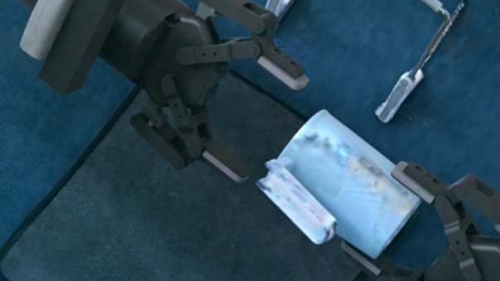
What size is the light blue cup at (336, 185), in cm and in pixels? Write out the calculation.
True size ~ 10.5 cm
Opposite edges: (291, 140), (391, 240)
Apparent size = sqrt((391 - 291)**2 + (240 - 140)**2) = 141 px
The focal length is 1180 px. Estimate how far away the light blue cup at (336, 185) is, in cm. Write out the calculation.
Depth = focal length * true size / apparent size = 1180 * 10.5 / 141 = 87.9 cm
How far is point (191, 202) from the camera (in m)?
1.111
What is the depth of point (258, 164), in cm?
111.8
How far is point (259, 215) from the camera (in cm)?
110.8
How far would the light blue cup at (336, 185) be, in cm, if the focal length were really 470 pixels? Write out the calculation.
Depth = focal length * true size / apparent size = 470 * 10.5 / 141 = 35.0 cm
